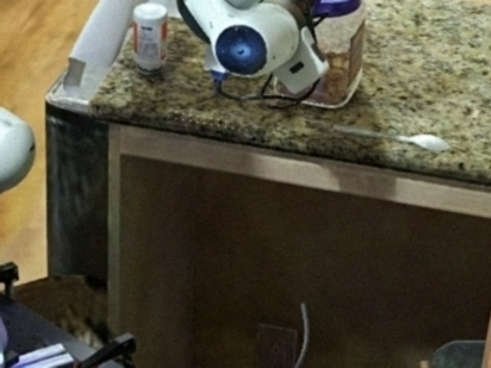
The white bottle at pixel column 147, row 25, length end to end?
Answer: ~0.3 ft
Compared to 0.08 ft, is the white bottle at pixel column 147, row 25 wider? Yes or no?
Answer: yes
